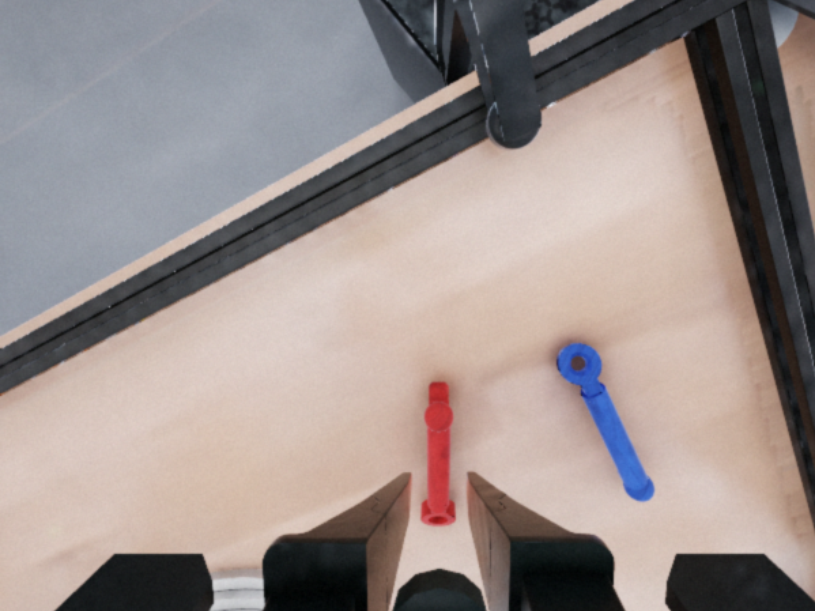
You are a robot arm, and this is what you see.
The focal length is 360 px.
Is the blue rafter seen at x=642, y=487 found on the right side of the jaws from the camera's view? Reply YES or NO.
YES

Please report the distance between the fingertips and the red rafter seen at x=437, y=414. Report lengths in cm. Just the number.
3.0

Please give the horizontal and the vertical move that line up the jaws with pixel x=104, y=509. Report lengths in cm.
left by 22.2, down by 6.4

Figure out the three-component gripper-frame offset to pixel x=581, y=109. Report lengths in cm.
right by 6.7, up by 17.3, forward by 1.8

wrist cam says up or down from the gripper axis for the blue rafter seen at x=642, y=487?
down

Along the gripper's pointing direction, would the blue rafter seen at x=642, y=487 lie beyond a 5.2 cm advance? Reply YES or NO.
NO

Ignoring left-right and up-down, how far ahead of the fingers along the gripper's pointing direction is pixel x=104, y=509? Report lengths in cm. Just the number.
6.1

